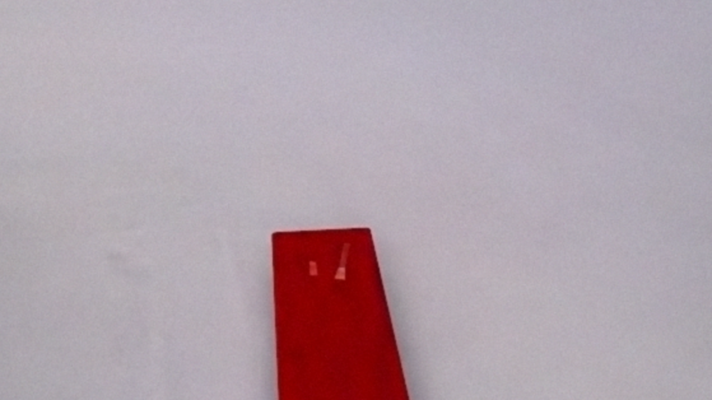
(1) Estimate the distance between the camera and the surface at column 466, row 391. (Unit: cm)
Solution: 17.6 cm
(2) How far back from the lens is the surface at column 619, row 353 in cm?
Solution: 18.8 cm
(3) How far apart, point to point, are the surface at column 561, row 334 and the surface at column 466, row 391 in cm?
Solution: 3.5 cm
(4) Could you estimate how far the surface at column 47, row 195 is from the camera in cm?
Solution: 23.7 cm
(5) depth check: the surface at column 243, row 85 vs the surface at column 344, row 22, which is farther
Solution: the surface at column 344, row 22
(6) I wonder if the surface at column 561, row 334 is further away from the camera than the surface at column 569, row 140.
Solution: no
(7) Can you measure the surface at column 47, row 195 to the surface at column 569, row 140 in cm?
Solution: 19.7 cm
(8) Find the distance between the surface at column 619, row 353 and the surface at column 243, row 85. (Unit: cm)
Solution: 19.3 cm
